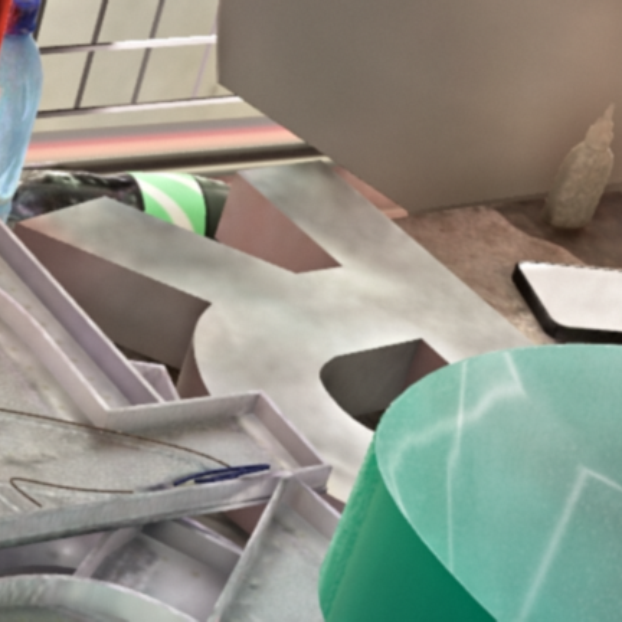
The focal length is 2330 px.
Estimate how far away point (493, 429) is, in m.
0.628
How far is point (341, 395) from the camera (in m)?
1.335
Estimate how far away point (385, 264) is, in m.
1.410
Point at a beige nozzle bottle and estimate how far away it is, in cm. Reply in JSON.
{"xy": [576, 174], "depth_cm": 159.2}
